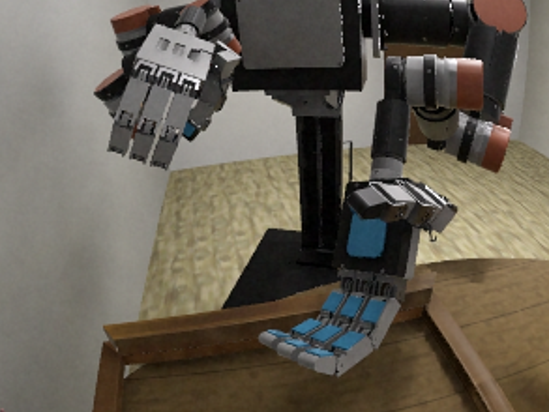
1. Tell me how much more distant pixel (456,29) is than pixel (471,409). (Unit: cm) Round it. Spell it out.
twenty-nine centimetres
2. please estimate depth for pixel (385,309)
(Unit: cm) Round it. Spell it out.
thirty-nine centimetres
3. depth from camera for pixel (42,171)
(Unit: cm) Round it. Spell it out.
eighty-five centimetres
